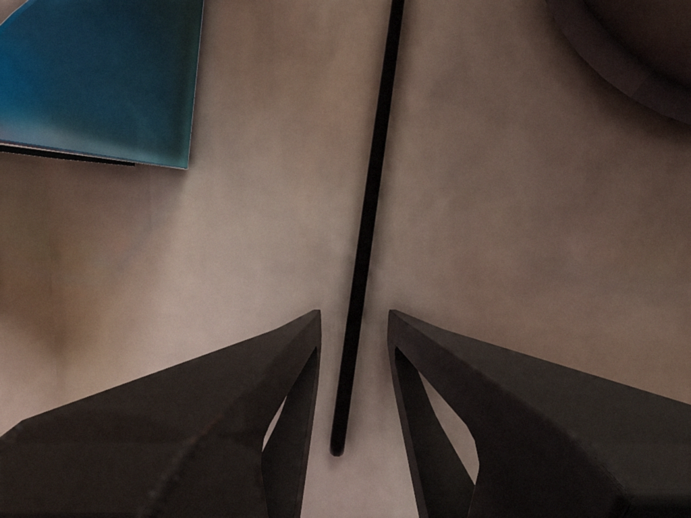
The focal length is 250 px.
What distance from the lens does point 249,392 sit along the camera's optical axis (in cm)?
3.1

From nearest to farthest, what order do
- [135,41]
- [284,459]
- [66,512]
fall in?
[66,512] < [284,459] < [135,41]

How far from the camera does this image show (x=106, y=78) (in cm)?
7.8

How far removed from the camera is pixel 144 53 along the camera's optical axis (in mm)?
88

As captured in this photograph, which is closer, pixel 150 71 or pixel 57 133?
pixel 57 133

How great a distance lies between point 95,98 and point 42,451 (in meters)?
0.098

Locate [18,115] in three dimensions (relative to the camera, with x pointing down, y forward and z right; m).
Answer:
(-0.035, 0.061, -0.079)

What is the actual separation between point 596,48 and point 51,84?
0.511 feet

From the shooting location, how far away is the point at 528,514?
27 mm

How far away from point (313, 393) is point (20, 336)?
0.142 m

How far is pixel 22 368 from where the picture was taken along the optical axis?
0.378ft

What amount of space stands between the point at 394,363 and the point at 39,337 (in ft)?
0.544

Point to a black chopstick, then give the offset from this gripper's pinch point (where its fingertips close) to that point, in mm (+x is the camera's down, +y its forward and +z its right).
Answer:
(354,301), offset (-9, 1, 0)

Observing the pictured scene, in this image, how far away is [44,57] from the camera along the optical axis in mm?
64

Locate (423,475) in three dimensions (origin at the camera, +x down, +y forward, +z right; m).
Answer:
(0.052, 0.060, 0.019)

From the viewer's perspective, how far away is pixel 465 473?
0.061 m

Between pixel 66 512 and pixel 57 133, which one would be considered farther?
pixel 57 133

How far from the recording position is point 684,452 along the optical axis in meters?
0.020
